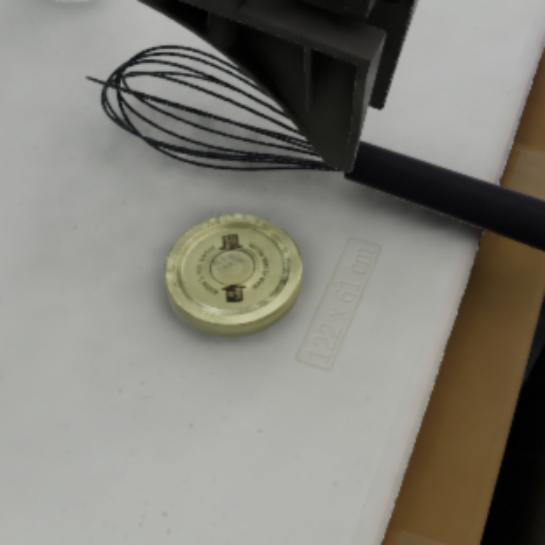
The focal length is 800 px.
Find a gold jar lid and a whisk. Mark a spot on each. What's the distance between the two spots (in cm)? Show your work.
Gold jar lid: pixel (255, 285), depth ≈ 37.3 cm
Whisk: pixel (486, 206), depth ≈ 38.8 cm
Difference across the image ≈ 11.7 cm
Depth difference = 38.8 - 37.3 = 1.5 cm
Total distance = √(difference across the image² + depth difference²) = √(11.7² + 1.5²) = 11.8 cm
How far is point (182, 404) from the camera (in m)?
0.349
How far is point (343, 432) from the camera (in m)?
0.342
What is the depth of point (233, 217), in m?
0.395
